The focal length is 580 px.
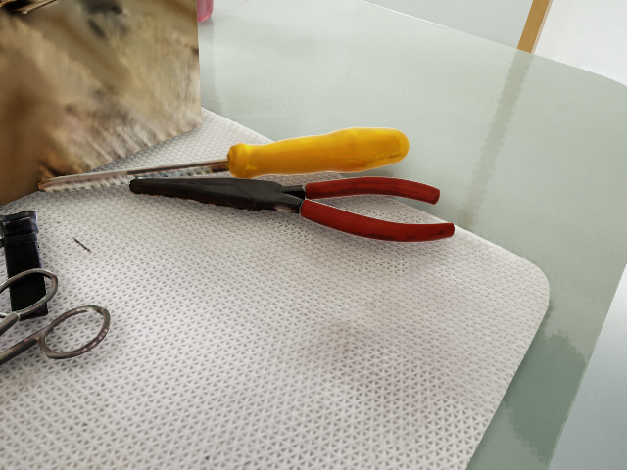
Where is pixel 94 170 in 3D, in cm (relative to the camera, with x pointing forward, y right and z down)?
(30.5, -11.6, -3.4)

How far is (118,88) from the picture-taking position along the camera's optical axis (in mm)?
295

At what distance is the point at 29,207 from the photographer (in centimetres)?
27.6

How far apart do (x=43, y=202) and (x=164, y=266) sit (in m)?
0.076

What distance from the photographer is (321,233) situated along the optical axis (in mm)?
285

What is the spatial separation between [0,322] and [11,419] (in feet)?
0.125

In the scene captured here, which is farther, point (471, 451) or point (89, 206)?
point (89, 206)

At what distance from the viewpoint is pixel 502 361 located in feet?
0.763

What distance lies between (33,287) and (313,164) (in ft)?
0.493

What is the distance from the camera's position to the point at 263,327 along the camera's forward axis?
0.763ft

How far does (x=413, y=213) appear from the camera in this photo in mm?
307

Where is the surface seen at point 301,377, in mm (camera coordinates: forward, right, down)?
(215, -5, 53)

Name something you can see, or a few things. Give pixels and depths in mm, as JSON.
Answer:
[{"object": "small silver scissors", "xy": [9, 355], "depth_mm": 202}]

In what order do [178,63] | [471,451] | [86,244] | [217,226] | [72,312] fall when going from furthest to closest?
[178,63]
[217,226]
[86,244]
[72,312]
[471,451]

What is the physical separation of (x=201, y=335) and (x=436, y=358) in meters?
0.094

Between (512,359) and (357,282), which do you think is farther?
(357,282)

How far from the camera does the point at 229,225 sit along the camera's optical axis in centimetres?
28.2

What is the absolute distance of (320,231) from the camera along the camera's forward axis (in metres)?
0.286
